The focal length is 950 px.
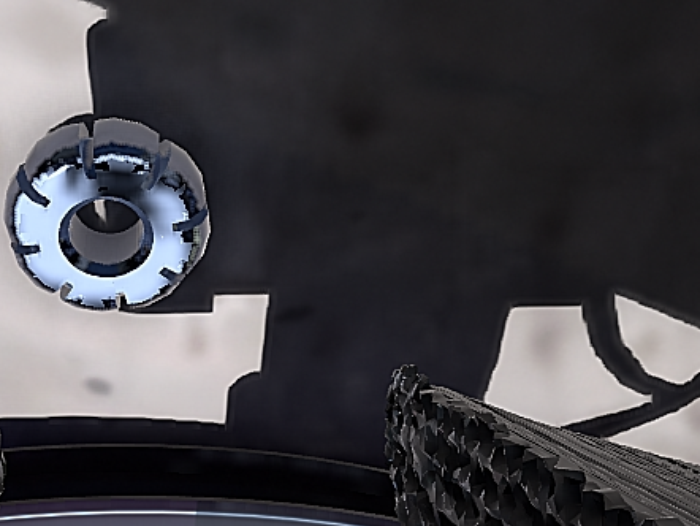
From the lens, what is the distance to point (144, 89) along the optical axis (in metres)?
0.177

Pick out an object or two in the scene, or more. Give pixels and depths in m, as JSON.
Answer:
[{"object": "bicycle wheel", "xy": [312, 507], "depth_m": 0.213}, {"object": "notched metal ring", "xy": [165, 170], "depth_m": 0.171}]

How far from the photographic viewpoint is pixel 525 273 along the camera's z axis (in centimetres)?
21.7

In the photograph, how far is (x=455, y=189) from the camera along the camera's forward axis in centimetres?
20.2

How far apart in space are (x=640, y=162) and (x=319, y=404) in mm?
88

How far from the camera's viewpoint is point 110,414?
0.719ft

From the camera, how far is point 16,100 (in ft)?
0.570

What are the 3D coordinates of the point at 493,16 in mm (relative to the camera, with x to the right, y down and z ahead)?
(26, -46, 183)

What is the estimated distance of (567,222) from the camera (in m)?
0.211

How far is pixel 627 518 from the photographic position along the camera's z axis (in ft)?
0.248

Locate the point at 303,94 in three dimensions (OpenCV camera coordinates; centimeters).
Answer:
(-0.9, -3.3, 18.4)

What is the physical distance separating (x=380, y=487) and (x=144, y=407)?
0.062 metres

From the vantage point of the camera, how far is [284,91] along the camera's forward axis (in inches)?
7.20
